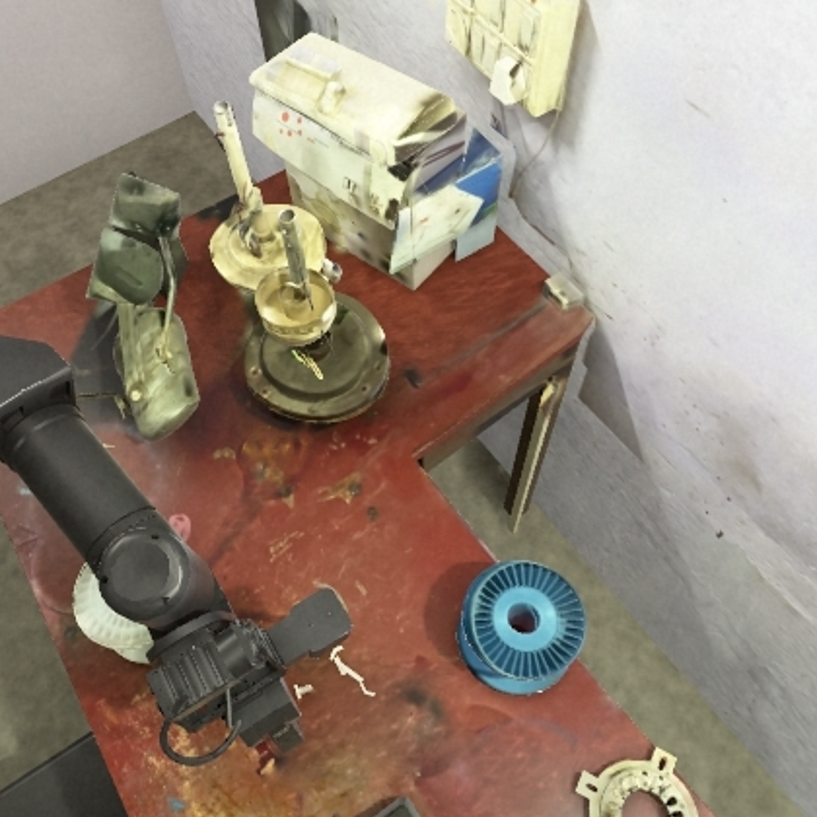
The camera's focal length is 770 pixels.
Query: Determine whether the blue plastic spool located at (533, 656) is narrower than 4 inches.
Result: No
